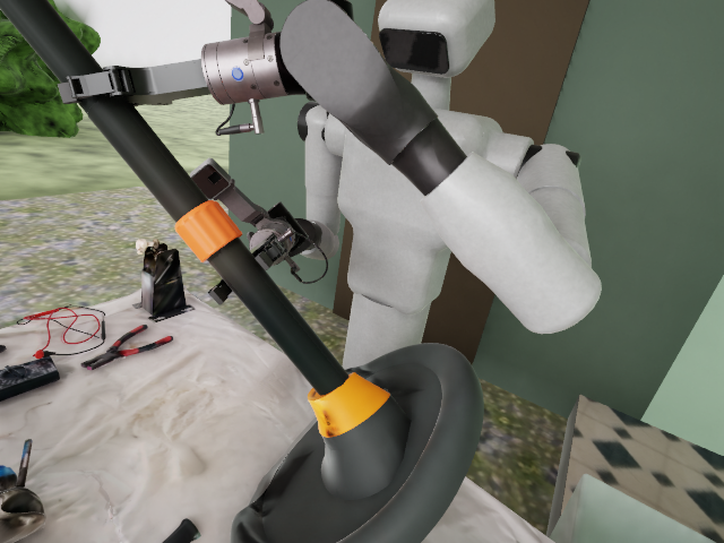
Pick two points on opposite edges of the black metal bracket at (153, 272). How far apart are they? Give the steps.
True span ~ 21.4 cm
Edges: (143, 238), (167, 318)
Span in the image = sqrt((167 - 143)**2 + (318 - 238)**2) = 84 px
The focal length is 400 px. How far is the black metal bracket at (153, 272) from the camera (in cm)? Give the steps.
Distance = focal length * true span / span in the image = 400 * 21.4 / 84 = 101.9 cm
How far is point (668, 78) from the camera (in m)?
1.406
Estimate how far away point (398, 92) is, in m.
0.345
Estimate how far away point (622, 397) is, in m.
1.772
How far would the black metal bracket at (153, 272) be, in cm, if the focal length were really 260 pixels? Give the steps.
Distance = focal length * true span / span in the image = 260 * 21.4 / 84 = 66.2 cm
